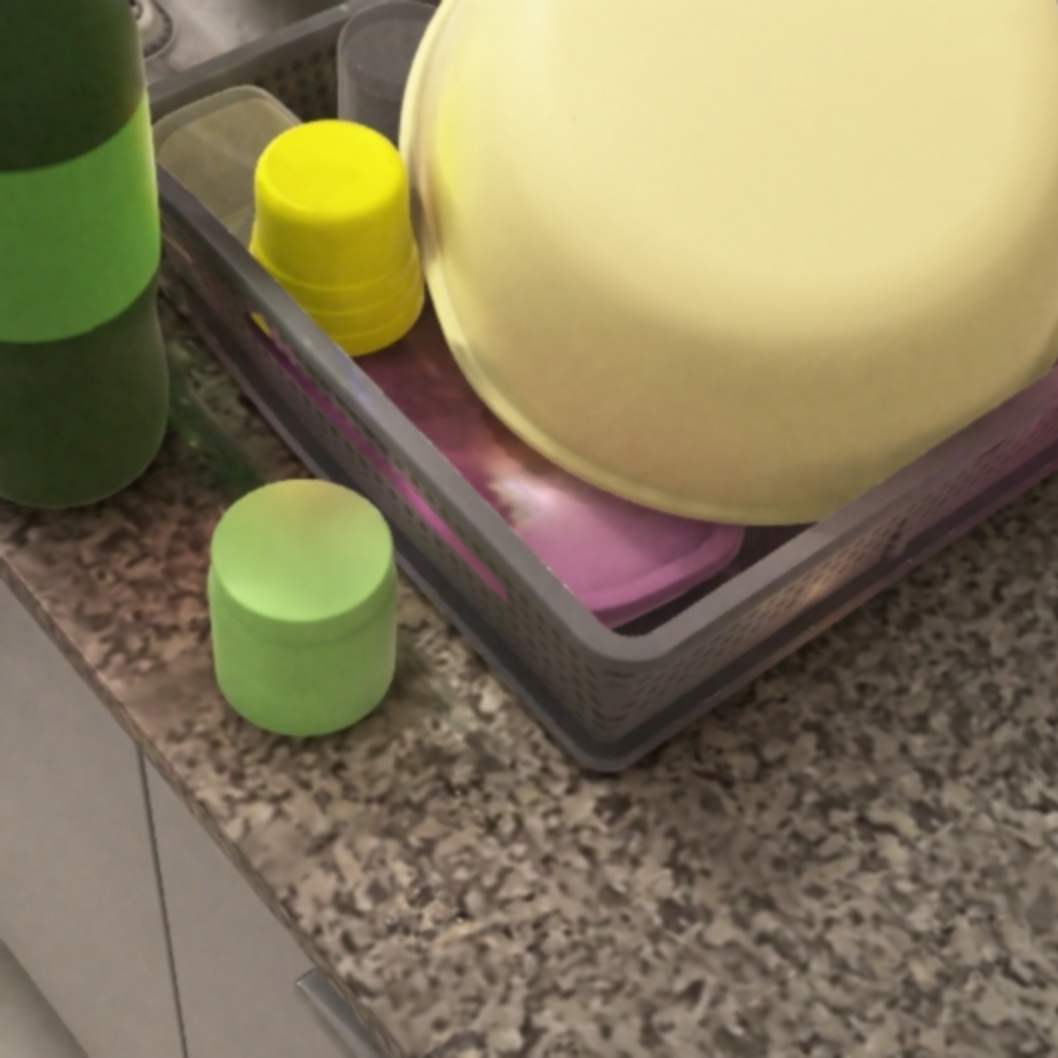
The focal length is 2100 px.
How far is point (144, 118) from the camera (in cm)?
77.9
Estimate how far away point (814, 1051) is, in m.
0.808
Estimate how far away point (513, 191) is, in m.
0.805
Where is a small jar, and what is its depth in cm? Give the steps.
Location: (287, 654)
Endpoints: (303, 479), (303, 736)
Apparent span = 736 - 479 = 257 px
True span: about 10.6 cm
Depth = focal length * true span / apparent span = 2100 * 10.6 / 257 = 86.6 cm
